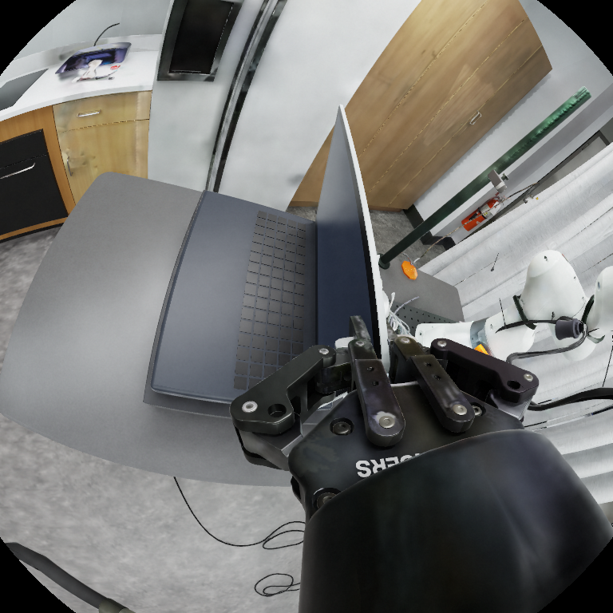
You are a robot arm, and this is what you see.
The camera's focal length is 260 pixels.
<question>How far off is the surface at 122,172 from the wooden door near 463,104? Round it. Tell me briefly.</question>
<answer>Best guess: 2.09 meters.</answer>
<question>camera-to-wooden door near 463,104 minus camera-to-surface at 365,266? Round it. Tell me briefly.</question>
<answer>About 1.00 meters.</answer>
<question>Is the surface at 386,277 less than 2 meters away from where the picture was taken? True or false?</question>
<answer>true</answer>
<question>From the camera's viewpoint, is the surface at 225,41 closer in than the surface at 454,77? True or false?</question>
<answer>true</answer>
